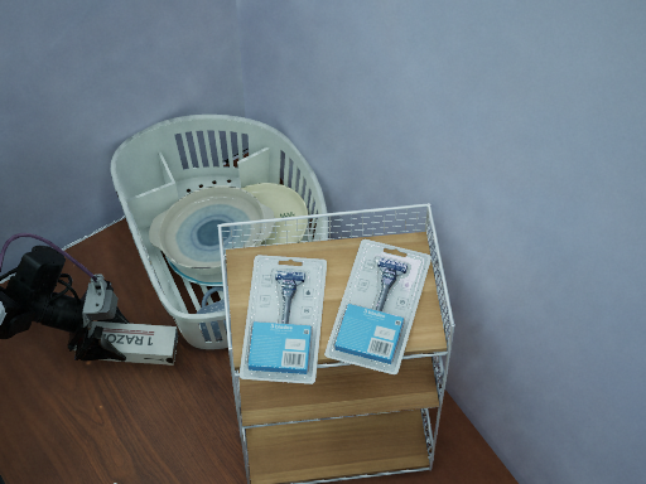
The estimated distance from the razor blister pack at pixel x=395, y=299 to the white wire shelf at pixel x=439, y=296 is 0.2 feet.
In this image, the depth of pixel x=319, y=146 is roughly 7.4 feet.
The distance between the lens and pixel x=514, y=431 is 6.9 feet.
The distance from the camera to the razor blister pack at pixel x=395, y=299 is 6.3 feet.
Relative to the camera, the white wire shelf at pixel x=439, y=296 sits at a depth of 6.3 feet.
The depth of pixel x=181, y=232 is 7.9 feet.
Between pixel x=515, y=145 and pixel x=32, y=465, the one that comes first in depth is pixel x=515, y=145.
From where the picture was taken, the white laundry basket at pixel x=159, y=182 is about 8.2 feet away.
